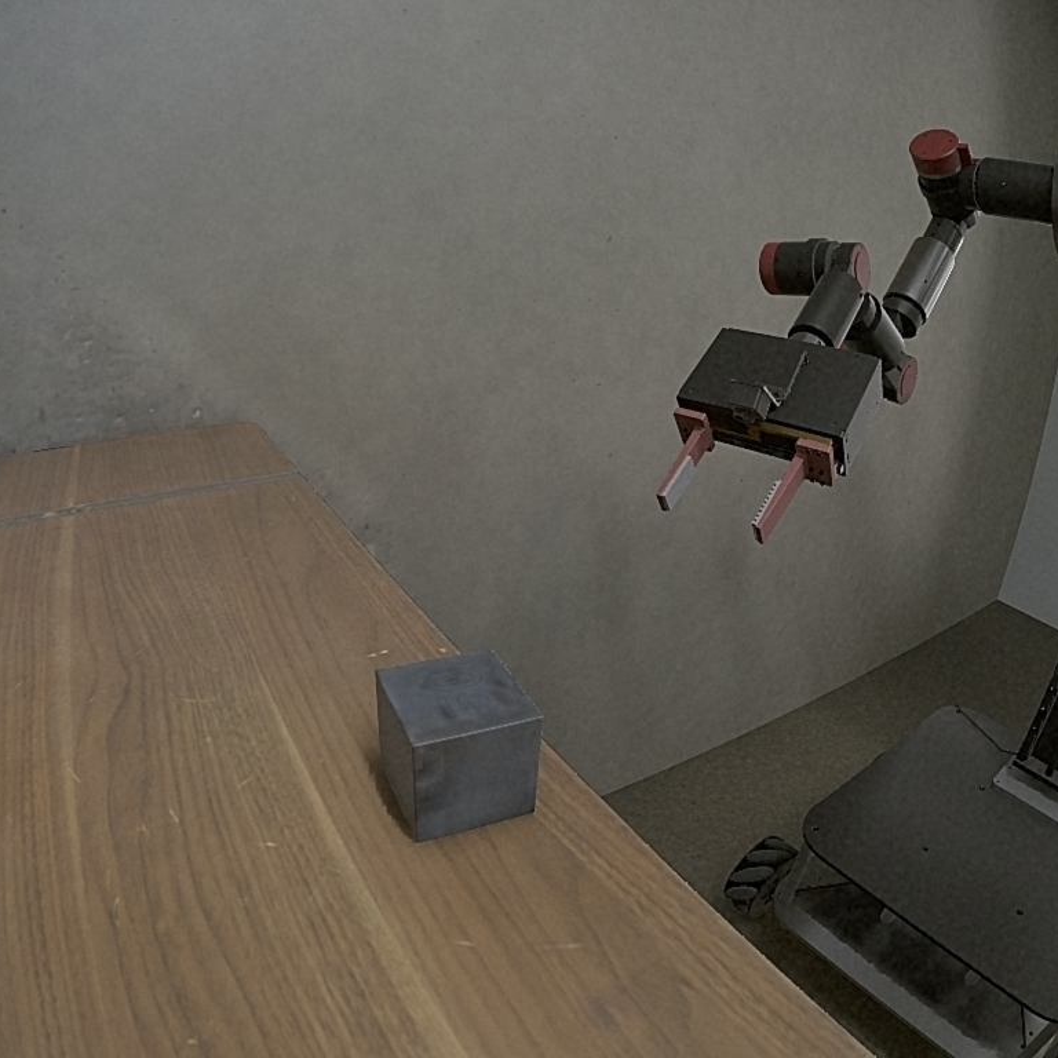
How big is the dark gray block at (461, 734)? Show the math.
Actual span ≈ 7.2 cm
Endpoints: (447, 657), (478, 827)
Span in the image = sqrt((478 - 447)^2 + (827 - 657)^2) = 173 px
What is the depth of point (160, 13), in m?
0.60
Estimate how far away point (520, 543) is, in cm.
111.9
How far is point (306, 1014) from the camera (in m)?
0.19
